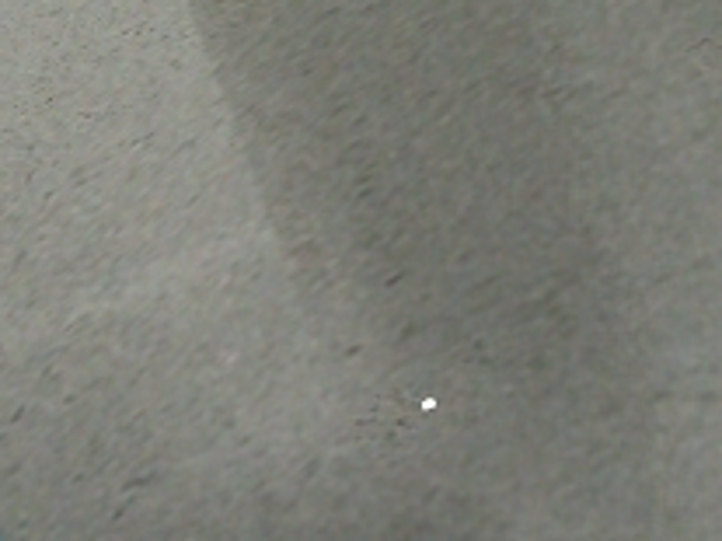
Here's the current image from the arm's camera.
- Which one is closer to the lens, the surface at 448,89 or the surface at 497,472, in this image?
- the surface at 497,472
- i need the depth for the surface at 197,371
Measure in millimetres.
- 484 millimeters
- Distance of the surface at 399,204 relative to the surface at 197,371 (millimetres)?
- 71 millimeters
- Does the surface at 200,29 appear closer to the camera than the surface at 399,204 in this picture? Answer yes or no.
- no
